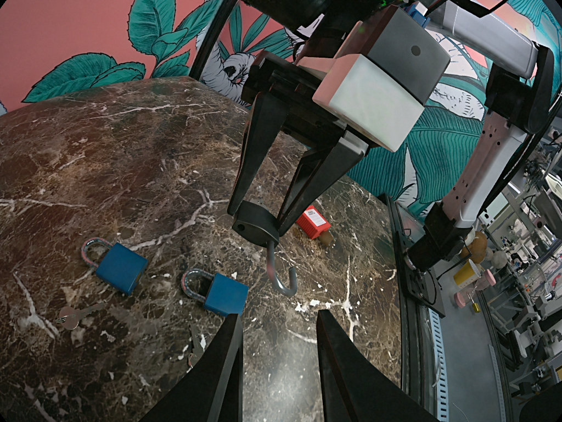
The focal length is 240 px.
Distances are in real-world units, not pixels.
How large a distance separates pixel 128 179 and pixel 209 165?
130 mm

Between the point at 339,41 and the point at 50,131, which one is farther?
the point at 50,131

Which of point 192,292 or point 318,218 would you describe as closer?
point 192,292

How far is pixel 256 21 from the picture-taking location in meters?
0.550

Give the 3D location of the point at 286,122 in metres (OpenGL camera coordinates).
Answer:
(0.004, 0.068, -0.174)

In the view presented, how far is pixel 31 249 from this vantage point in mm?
126

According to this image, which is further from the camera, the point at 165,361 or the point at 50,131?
the point at 50,131

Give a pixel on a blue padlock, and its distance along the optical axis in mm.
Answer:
[230, 301], 197 mm

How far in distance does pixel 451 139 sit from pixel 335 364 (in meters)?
0.736

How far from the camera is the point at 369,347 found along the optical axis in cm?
24.9

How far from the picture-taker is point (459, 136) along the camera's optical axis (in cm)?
54.0

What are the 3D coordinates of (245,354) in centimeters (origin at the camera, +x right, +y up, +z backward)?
(-3.1, -12.5, -18.1)

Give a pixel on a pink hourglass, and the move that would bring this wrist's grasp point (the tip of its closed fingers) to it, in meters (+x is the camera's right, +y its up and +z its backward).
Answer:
[487, 281], offset (0.483, -0.116, -0.298)

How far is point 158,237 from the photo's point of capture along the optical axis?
22.0cm

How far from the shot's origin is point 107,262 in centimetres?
15.8

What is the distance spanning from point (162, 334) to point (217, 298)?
58mm

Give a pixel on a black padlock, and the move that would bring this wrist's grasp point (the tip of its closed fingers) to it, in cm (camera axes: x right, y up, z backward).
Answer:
(265,228), offset (-0.9, 3.8, -5.4)

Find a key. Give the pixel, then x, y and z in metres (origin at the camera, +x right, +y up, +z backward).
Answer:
(70, 320), at (-0.160, -0.083, -0.117)

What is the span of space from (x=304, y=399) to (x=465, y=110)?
2.487 ft

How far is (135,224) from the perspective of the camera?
8.38 inches

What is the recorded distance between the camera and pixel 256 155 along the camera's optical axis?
0.449 ft
